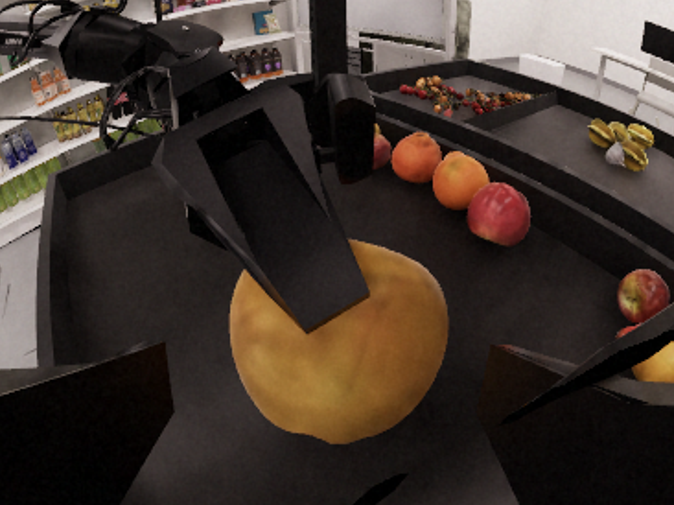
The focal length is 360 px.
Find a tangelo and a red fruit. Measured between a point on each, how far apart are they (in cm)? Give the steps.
Tangelo: pixel (426, 153), depth ≈ 60.9 cm
Red fruit: pixel (639, 297), depth ≈ 33.6 cm
Difference across the image ≈ 32.0 cm
Depth difference = 60.9 − 33.6 = 27.3 cm
Total distance = √(difference across the image² + depth difference²) = √(32.0² + 27.3²) = 42.1 cm
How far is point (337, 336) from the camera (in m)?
0.10
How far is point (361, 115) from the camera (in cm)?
18.4
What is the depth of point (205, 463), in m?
0.29
